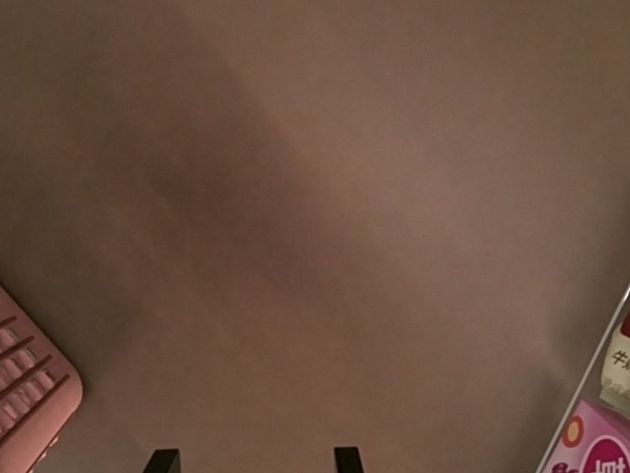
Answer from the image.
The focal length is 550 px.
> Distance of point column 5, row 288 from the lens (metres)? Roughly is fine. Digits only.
0.45
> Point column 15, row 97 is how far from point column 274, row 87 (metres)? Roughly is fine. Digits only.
0.21
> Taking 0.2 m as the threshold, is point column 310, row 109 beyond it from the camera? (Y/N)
Y.
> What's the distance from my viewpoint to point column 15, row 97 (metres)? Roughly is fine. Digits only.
0.43
